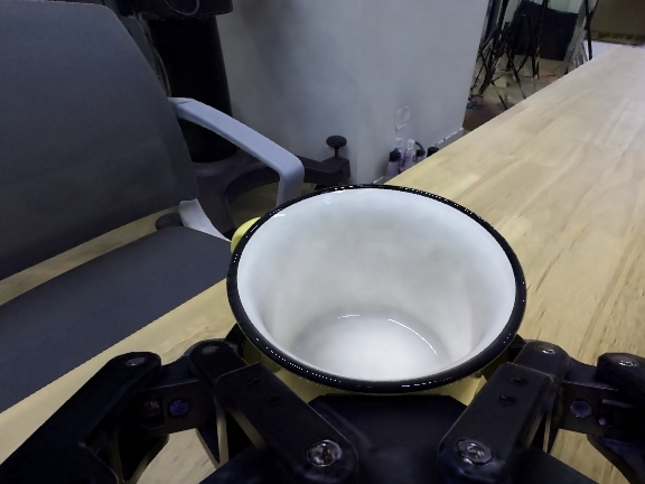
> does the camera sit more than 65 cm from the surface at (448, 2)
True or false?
true
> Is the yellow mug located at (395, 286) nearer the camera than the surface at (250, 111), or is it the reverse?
the yellow mug located at (395, 286)
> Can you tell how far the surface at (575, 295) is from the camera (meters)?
0.245 m
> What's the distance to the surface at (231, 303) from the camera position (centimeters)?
10.6 cm
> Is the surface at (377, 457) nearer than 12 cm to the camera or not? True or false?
true
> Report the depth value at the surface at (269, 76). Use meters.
1.640 m
